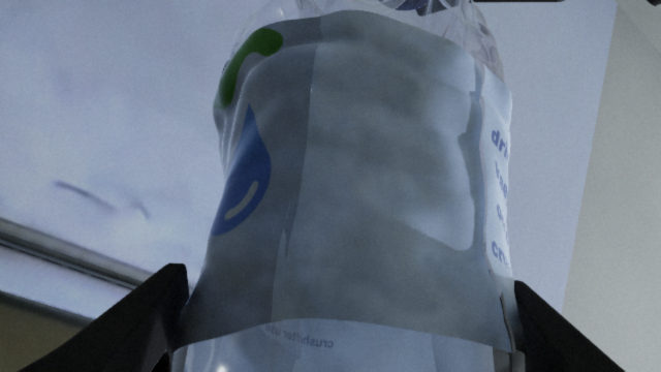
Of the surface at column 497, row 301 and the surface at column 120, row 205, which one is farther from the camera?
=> The surface at column 120, row 205
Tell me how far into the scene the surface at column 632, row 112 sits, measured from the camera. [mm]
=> ~1127 millimeters
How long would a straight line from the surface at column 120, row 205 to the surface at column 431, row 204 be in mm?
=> ~495 millimeters
